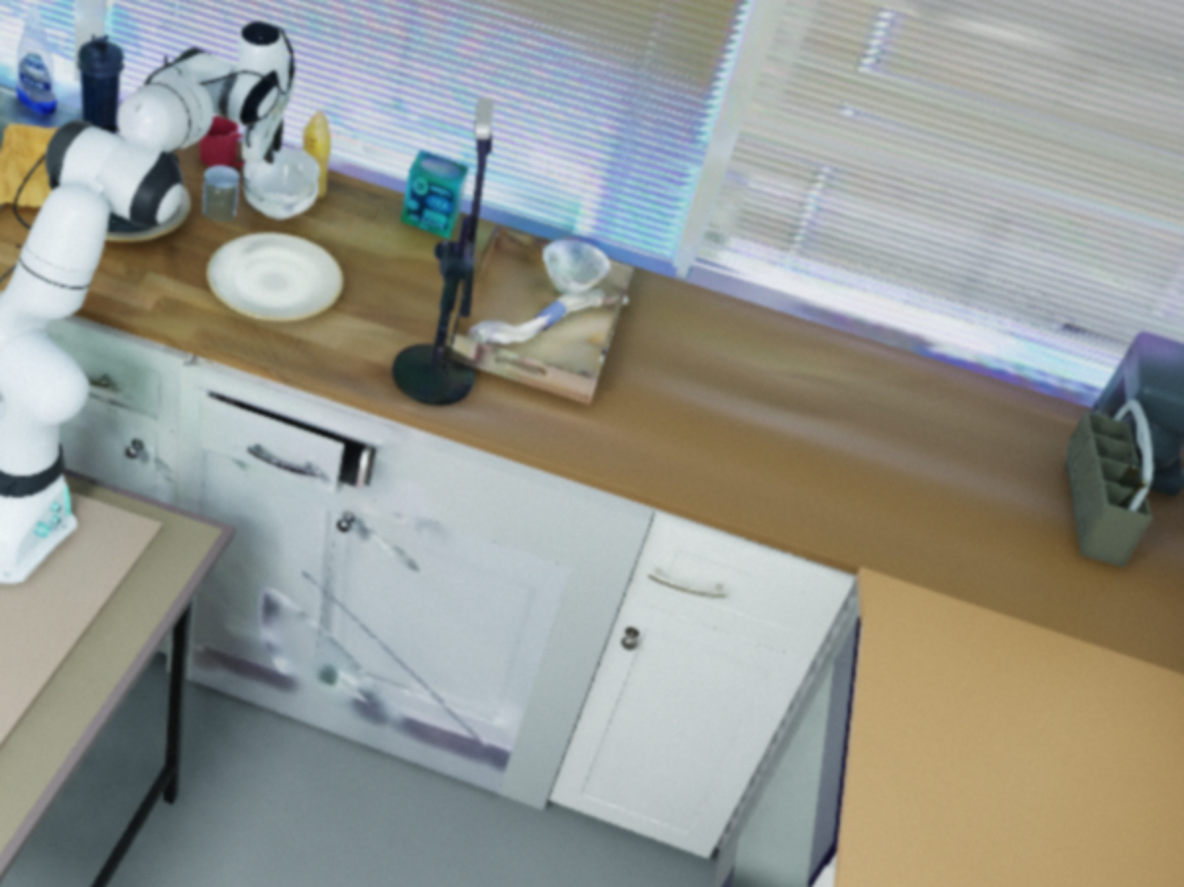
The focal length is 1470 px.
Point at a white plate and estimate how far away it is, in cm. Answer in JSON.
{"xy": [297, 272], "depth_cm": 286.9}
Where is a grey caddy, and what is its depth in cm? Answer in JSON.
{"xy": [1110, 528], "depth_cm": 255.1}
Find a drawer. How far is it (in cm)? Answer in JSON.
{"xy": [712, 571], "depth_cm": 259.9}
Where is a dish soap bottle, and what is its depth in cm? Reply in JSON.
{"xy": [40, 63], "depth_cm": 305.7}
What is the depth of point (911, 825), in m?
2.136
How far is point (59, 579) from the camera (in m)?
2.390
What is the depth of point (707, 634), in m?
2.696
